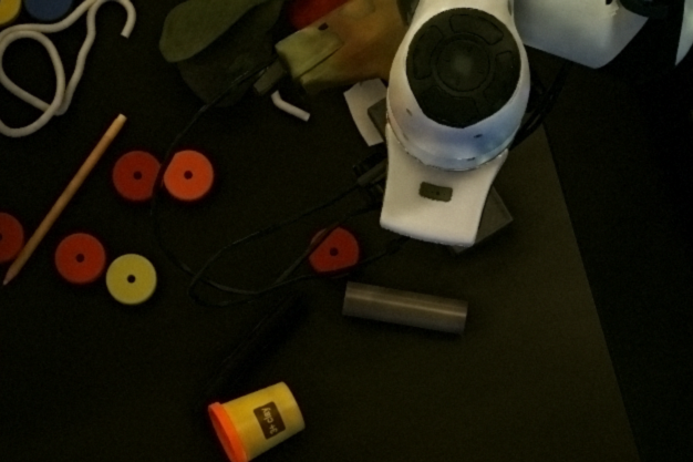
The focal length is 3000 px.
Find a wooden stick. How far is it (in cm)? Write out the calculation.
Pixel: (22, 255)
Edges: (1, 287), (123, 115)
Size in the image = √((123 - 1)² + (287 - 115)²) = 211 px
Actual size ≈ 15.4 cm
Depth = focal length · actual size / size in the image = 3000 · 15.4 / 211 = 219.0 cm
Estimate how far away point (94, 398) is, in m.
2.178
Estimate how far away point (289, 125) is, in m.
2.199
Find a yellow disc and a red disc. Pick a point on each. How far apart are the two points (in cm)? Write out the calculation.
Yellow disc: pixel (144, 269), depth ≈ 217.6 cm
Red disc: pixel (122, 176), depth ≈ 218.1 cm
Offset across the image ≈ 7.0 cm
Depth offset = 218.1 - 217.6 = 0.5 cm
Distance = √(offset across the image² + depth offset²) = √(7.0² + 0.5²) = 7.0 cm
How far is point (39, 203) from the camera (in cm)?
218.9
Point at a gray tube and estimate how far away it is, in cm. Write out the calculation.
Pixel: (406, 308)
Edges: (344, 297), (466, 318)
Size in the image = √((466 - 344)² + (318 - 297)²) = 124 px
Actual size ≈ 8.9 cm
Depth = focal length · actual size / size in the image = 3000 · 8.9 / 124 = 215.3 cm
